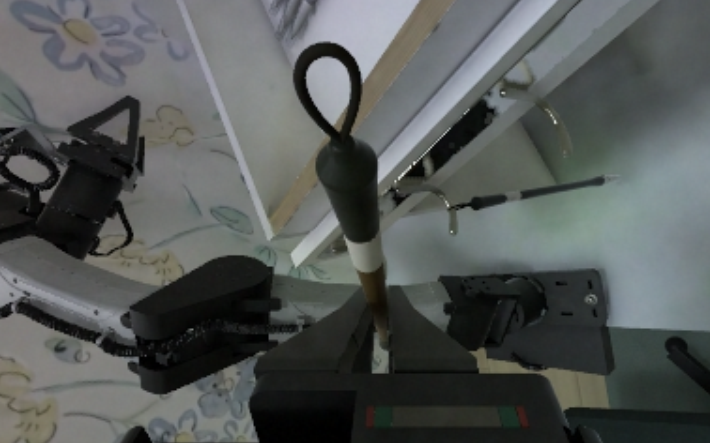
[request] Find the difference in distance from the camera, the point at (x=611, y=256) versus the dark brush @ (x=478, y=203).
[reply] Approx. 7.6 inches.
[request] Find the depth of the brown calligraphy brush @ (x=342, y=179).
[reply] Approx. 2.4 inches.
[request] How far does the point at (x=449, y=132) lie from the point of view of this shot?
[reply] Approx. 7.3 inches.
